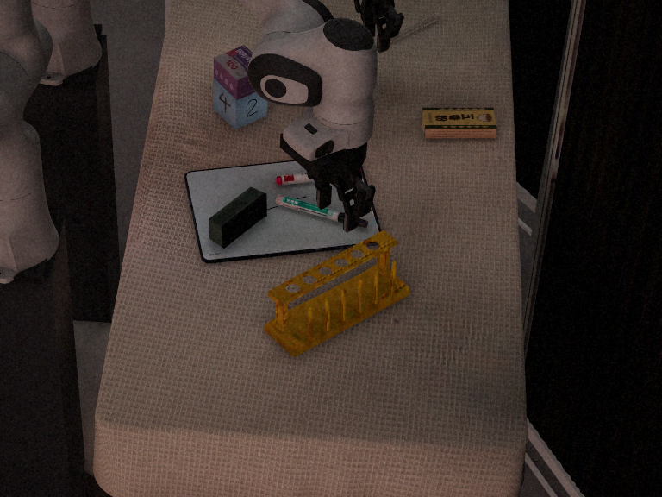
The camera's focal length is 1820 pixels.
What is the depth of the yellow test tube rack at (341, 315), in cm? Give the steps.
Actual size ≈ 22.9 cm
Edges: (266, 332), (396, 261)
Apparent size = sqrt((396 - 266)^2 + (332 - 261)^2) = 148 px
Distance = focal length * actual size / apparent size = 1820 * 22.9 / 148 = 281.6 cm
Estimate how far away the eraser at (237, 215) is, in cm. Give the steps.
Actual size ≈ 11.8 cm
Edges: (209, 238), (266, 194)
Apparent size = sqrt((266 - 209)^2 + (238 - 194)^2) = 72 px
Distance = focal length * actual size / apparent size = 1820 * 11.8 / 72 = 298.3 cm
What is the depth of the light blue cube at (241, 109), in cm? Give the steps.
Actual size ≈ 9.4 cm
Edges: (212, 99), (263, 117)
Apparent size = sqrt((263 - 212)^2 + (117 - 99)^2) = 54 px
Distance = focal length * actual size / apparent size = 1820 * 9.4 / 54 = 316.8 cm
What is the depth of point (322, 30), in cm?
249.1
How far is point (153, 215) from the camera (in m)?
3.00
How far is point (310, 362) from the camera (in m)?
2.77
